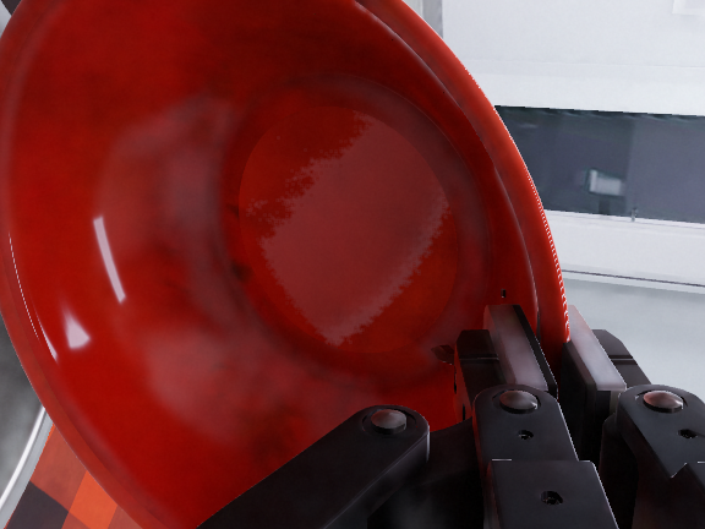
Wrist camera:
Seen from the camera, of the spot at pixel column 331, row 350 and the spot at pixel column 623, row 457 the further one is the spot at pixel column 331, row 350.
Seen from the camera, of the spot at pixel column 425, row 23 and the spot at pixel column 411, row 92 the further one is the spot at pixel column 411, row 92.
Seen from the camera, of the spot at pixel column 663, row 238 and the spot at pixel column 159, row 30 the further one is the spot at pixel column 663, row 238.
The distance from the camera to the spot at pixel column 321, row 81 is 21.8 centimetres.
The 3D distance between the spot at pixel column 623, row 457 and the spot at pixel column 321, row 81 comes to 13.1 centimetres.
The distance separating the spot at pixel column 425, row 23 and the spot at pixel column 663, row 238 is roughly 201.7 centimetres.
